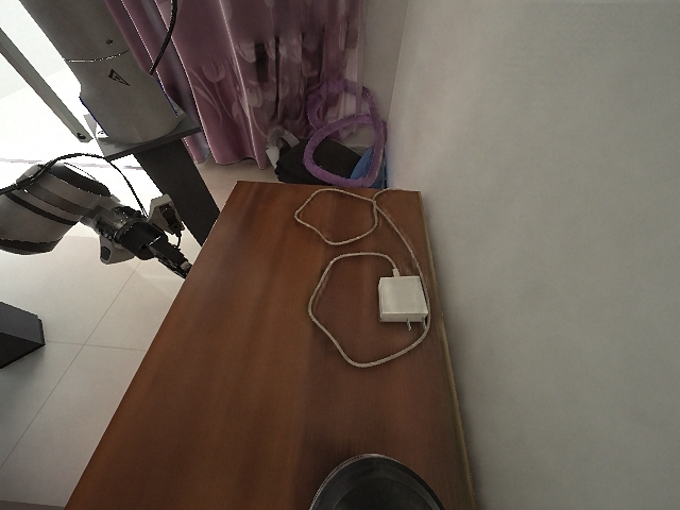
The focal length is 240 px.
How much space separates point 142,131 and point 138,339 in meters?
0.597

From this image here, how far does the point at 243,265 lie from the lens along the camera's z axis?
1.228 ft

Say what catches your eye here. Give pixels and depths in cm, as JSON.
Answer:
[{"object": "white charging cable", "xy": [379, 361], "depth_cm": 28.7}, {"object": "white charger plug", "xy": [404, 304], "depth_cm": 30.9}, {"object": "purple hoop", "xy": [379, 148], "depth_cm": 99.9}]

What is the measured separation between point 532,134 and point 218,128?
1.132m

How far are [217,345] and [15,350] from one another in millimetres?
844

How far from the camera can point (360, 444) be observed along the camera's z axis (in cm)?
24.7

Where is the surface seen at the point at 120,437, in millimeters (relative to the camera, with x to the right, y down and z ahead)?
(-227, 188, 248)

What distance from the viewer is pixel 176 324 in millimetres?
318

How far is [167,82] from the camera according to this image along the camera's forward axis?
0.884 m

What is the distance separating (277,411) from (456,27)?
0.598m

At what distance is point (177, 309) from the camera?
0.330 metres

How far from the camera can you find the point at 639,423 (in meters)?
0.115

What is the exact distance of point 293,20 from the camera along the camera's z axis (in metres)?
0.822

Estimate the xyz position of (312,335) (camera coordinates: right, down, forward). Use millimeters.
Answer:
(-35, 104, 312)

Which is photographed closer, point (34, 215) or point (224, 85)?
point (34, 215)

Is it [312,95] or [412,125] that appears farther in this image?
[312,95]

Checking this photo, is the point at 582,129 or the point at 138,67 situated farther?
the point at 138,67

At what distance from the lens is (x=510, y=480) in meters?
0.196
